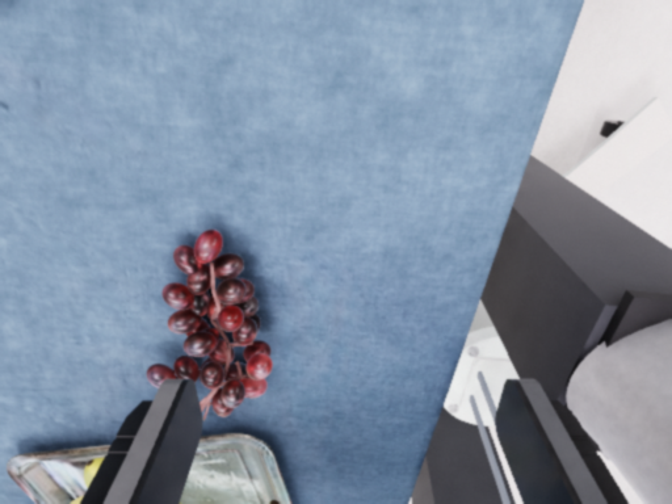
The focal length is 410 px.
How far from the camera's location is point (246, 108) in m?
0.250

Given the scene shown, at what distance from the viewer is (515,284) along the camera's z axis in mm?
464

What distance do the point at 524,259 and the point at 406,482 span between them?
0.885 feet

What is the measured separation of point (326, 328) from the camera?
329mm

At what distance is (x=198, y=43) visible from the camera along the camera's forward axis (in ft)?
0.766

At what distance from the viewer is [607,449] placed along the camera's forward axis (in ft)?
1.054

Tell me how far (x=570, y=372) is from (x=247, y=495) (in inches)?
13.73

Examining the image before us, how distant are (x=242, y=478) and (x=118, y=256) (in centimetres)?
27.0

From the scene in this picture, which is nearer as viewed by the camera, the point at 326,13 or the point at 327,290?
the point at 326,13

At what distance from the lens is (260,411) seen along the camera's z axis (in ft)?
1.240

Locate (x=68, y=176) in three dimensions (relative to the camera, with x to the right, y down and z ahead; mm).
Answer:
(-181, -51, 274)

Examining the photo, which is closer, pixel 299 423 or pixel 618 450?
pixel 618 450

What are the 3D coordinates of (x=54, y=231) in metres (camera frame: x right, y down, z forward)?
(-0.204, -0.015, 0.294)

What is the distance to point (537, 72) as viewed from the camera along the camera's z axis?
0.236m

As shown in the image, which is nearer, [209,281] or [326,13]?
[326,13]

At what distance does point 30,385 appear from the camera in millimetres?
370

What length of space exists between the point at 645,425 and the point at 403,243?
8.21 inches
